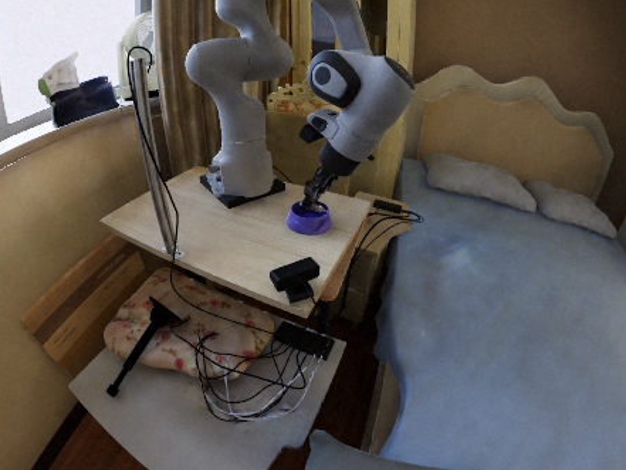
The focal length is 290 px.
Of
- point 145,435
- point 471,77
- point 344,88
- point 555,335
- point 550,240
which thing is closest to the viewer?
point 344,88

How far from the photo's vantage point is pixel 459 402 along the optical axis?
1.759ft

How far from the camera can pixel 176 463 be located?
42.9 cm

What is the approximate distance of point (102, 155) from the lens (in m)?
0.769

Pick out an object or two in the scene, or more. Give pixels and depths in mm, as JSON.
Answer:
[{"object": "black stand", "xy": [161, 318], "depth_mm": 619}, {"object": "webcam", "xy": [293, 288], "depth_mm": 460}, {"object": "dark bag", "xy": [66, 87], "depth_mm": 586}]

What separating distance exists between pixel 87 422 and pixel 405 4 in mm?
2316

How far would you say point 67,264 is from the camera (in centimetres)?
69.7

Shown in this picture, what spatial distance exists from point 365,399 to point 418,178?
46.55 inches

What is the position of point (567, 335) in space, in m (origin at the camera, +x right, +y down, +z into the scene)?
(0.836, 0.323, 0.654)

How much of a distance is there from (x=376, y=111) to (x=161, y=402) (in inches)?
29.84

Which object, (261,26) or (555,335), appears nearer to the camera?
(261,26)

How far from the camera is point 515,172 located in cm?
163.2

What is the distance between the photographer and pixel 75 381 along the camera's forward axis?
527 mm

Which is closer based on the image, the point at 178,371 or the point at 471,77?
the point at 178,371

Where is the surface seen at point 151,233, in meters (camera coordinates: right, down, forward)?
(-0.371, -0.004, 0.595)

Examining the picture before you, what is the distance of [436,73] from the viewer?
5.014 feet

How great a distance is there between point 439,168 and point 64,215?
1.669 metres

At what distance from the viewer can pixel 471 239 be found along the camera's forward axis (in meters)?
1.080
